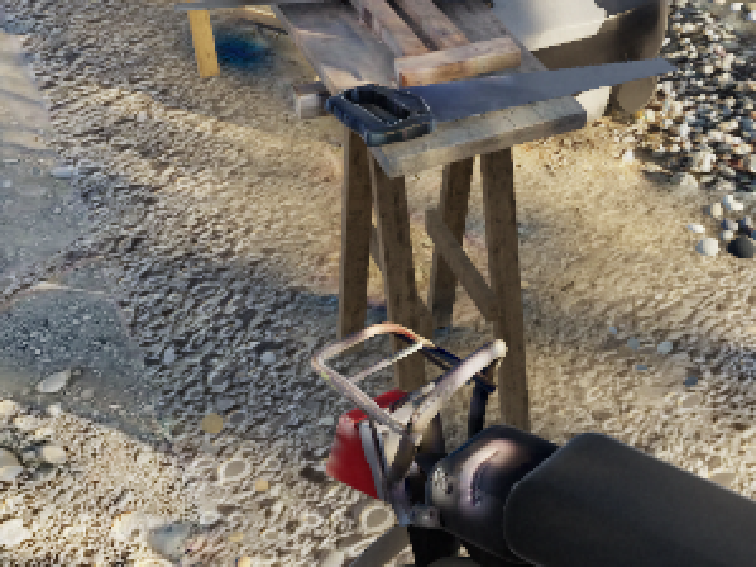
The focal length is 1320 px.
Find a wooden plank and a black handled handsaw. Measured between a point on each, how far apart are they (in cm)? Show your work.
Wooden plank: at (484, 56), depth ≈ 200.2 cm
Black handled handsaw: at (423, 117), depth ≈ 187.5 cm
Gap in the image plane ≈ 13.6 cm
Depth gap = 200.2 − 187.5 = 12.7 cm
Straight-line distance = √(gap in the image plane² + depth gap²) = √(13.6² + 12.7²) = 18.6 cm
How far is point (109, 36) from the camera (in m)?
3.600
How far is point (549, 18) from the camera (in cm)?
299.6
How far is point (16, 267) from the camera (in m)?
2.823
